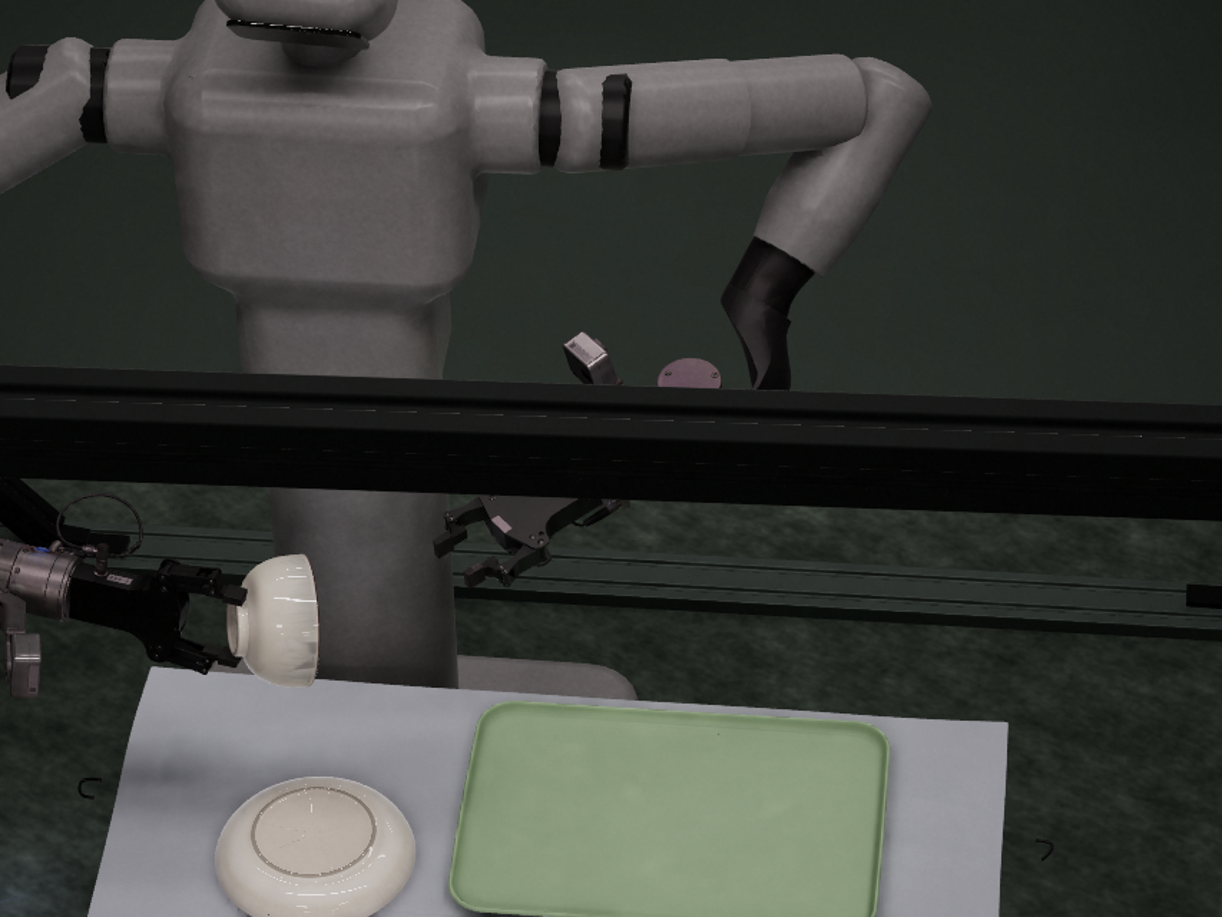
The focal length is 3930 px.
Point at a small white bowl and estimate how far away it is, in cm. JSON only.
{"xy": [274, 598], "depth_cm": 329.2}
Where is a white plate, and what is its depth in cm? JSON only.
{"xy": [358, 838], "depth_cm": 347.1}
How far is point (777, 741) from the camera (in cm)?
357.9
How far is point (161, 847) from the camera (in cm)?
351.2
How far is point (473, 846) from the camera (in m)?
3.495
